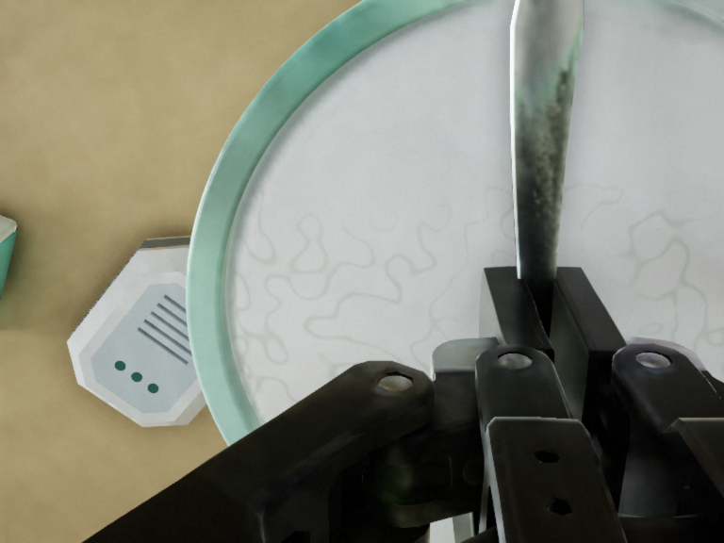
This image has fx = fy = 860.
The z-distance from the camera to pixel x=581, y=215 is eighteen centimetres.
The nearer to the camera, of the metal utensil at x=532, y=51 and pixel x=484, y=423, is pixel x=484, y=423.
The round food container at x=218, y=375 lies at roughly twenty centimetres from the camera.
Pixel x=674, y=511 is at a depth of ten centimetres.
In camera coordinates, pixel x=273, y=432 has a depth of eleven centimetres.
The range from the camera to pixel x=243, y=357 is twenty centimetres.
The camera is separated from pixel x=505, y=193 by eighteen centimetres.
